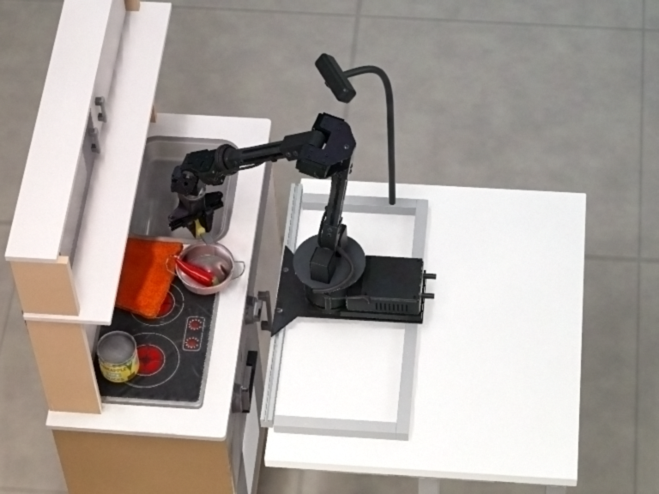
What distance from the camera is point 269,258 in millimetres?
3932

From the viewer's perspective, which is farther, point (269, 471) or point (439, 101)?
point (439, 101)

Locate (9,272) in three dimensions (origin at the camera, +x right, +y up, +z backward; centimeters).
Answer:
(-63.3, -5.0, -430.0)

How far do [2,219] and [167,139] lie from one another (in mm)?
695

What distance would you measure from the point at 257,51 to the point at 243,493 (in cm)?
121.1

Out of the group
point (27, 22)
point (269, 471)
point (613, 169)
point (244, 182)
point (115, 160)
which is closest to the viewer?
point (115, 160)

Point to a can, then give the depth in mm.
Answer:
(128,374), 3492 mm

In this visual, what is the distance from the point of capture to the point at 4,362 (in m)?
4.171

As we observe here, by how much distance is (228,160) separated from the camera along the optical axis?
339.1 cm

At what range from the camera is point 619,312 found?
4.191 m

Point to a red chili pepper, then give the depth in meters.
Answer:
(194, 275), 3.590 meters

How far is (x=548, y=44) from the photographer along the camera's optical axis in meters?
4.610

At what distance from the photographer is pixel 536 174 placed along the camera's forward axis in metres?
4.401

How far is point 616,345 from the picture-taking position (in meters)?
4.146

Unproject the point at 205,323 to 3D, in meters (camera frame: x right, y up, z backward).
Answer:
(-0.203, -0.126, -3.566)

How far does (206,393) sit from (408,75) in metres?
1.285

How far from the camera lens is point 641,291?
13.843ft

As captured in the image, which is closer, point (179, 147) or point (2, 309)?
point (179, 147)

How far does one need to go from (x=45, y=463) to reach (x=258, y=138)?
29.53 inches
